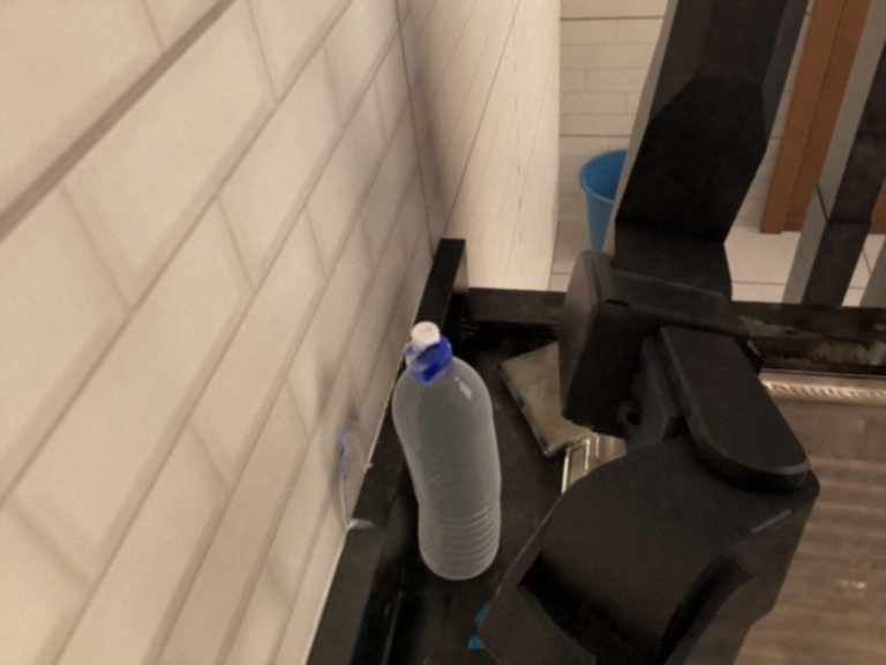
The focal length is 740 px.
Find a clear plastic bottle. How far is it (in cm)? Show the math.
Position in the image: (460, 522)
Endpoints: (412, 478), (499, 460)
Size in the image = sqrt((499 - 412)**2 + (478 - 460)**2) = 89 px
Actual size ~ 6.0 cm
Distance from the camera = focal length * actual size / size in the image = 740 * 6.0 / 89 = 49.9 cm
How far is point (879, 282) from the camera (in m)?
0.889
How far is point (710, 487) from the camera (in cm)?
28.7
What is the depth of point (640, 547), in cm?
26.0
